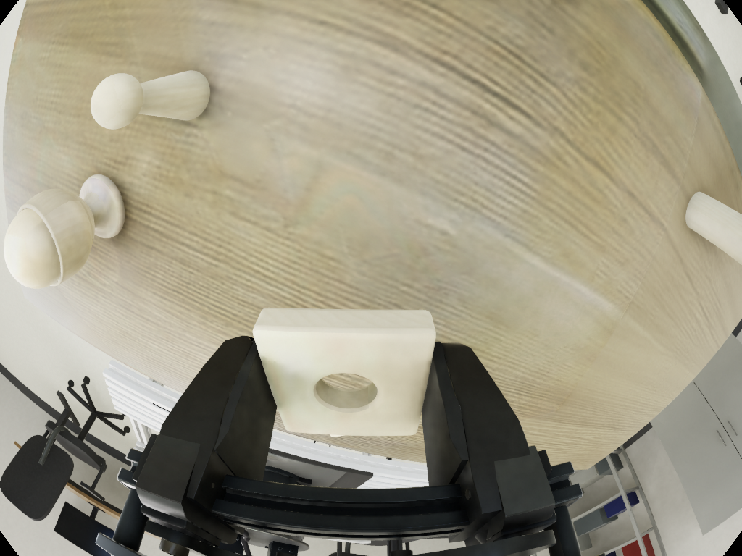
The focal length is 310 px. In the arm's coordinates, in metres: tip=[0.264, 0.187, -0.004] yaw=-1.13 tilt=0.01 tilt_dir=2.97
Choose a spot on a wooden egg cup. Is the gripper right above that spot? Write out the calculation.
Wooden egg cup: pixel (59, 207)
Spot straight below the gripper: (358, 246)
Error right in the picture ~ -0.139 m
Error up in the picture ~ 0.048 m
Picture right, in the arm's axes = (cos(yaw), sin(yaw)) = (cos(-1.13), sin(-1.13)) = (0.427, -0.904)
Picture up, in the arm's axes = (-sin(yaw), cos(yaw)) = (0.904, 0.427)
Move = error right * picture right + error up * picture up = -0.139 * (0.427, -0.904) + 0.048 * (0.904, 0.427) = (-0.016, 0.146) m
New position = tip + move = (0.264, 0.187) + (-0.016, 0.146) = (0.248, 0.333) m
Distance to move = sqrt((-0.016)**2 + 0.146**2) = 0.147 m
Lined up (within 0.02 m)? 0.147 >= 0.02, so no
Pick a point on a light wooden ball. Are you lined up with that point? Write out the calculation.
Light wooden ball: pixel (41, 262)
Spot straight below the gripper: (358, 246)
Error right in the picture ~ -0.140 m
Error up in the picture ~ 0.029 m (as if seen from straight overhead; perspective puts the point's pixel below the landing spot)
Picture right, in the arm's axes = (cos(yaw), sin(yaw)) = (cos(-1.13), sin(-1.13)) = (0.427, -0.904)
Picture up, in the arm's axes = (-sin(yaw), cos(yaw)) = (0.904, 0.427)
Move = error right * picture right + error up * picture up = -0.140 * (0.427, -0.904) + 0.029 * (0.904, 0.427) = (-0.034, 0.139) m
New position = tip + move = (0.264, 0.187) + (-0.034, 0.139) = (0.230, 0.326) m
Distance to move = sqrt((-0.034)**2 + 0.139**2) = 0.143 m
Lined up (within 0.02 m)? 0.143 >= 0.02, so no
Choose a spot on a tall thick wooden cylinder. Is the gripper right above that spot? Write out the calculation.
Tall thick wooden cylinder: pixel (715, 229)
Spot straight below the gripper: (358, 246)
Error right in the picture ~ 0.228 m
Error up in the picture ~ 0.037 m
Picture right, in the arm's axes = (cos(yaw), sin(yaw)) = (cos(-1.13), sin(-1.13)) = (0.427, -0.904)
Picture up, in the arm's axes = (-sin(yaw), cos(yaw)) = (0.904, 0.427)
Move = error right * picture right + error up * picture up = 0.228 * (0.427, -0.904) + 0.037 * (0.904, 0.427) = (0.131, -0.190) m
New position = tip + move = (0.264, 0.187) + (0.131, -0.190) = (0.395, -0.003) m
Distance to move = sqrt(0.131**2 + (-0.190)**2) = 0.231 m
Lined up (within 0.02 m)? 0.231 >= 0.02, so no
